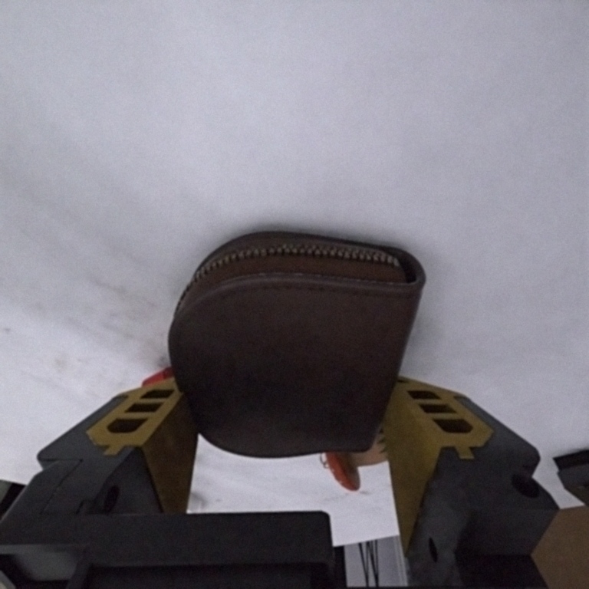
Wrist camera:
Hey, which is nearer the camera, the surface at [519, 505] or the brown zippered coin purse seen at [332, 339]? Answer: Going with the surface at [519, 505].
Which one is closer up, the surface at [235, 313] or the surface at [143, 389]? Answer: The surface at [235, 313], by the look of it.
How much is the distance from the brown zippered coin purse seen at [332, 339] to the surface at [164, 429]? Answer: It comes to 6.1 cm.
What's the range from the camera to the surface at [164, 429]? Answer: Estimated at 10.3 cm.
